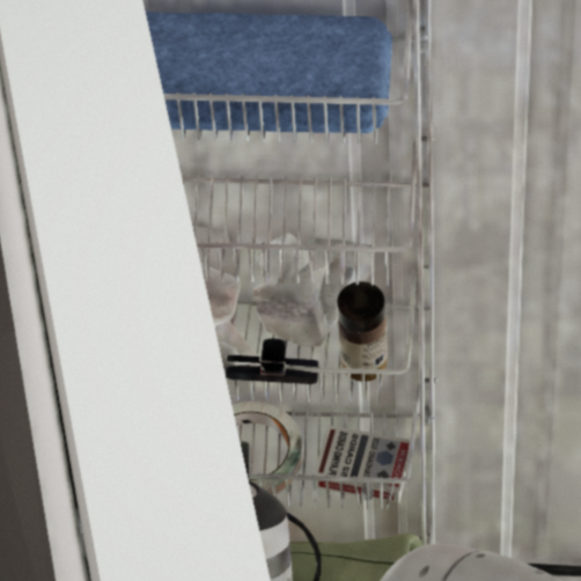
Point (243, 411) appears at a camera distance of 2.99 m.
The camera sees point (318, 324) at a depth of 2.80 m.
Point (442, 27) appears at a camera distance of 2.51 m.
The real-world distance between point (432, 234) and point (288, 306) is approximately 0.15 m.
The distance between the lens and point (75, 135) is 1.24 m.
